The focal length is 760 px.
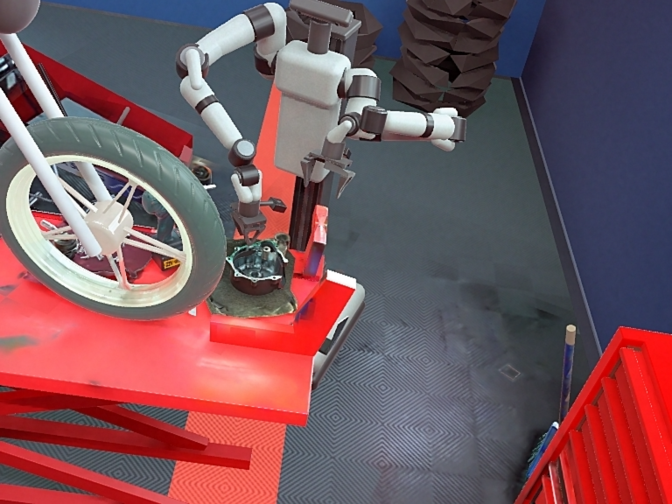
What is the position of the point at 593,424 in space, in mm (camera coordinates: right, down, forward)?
(614, 412, 1816)

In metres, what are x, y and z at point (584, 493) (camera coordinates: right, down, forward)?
(0.583, 0.567, 1.786)

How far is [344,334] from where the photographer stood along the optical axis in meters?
2.83

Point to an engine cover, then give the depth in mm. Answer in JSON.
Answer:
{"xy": [260, 268], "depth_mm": 2181}

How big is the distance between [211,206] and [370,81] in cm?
67.7

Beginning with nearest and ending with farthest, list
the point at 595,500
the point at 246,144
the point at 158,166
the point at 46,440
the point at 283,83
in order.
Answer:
1. the point at 158,166
2. the point at 595,500
3. the point at 246,144
4. the point at 283,83
5. the point at 46,440

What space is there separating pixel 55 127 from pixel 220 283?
67.7 cm

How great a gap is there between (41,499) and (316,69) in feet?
4.81

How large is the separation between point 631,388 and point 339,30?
124.5cm

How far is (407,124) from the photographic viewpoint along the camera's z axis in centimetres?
194.7

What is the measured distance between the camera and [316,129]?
2253 mm

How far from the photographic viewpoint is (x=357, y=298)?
2.87 metres

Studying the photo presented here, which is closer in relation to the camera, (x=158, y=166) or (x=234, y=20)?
(x=158, y=166)

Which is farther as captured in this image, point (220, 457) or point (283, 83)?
point (220, 457)

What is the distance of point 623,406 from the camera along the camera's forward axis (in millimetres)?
1738

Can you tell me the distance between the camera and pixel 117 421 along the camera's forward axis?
235.1 centimetres

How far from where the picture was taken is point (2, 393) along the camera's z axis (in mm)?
2017

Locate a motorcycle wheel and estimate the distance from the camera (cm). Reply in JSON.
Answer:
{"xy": [52, 268], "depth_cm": 190.9}

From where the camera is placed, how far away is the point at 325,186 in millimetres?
2562
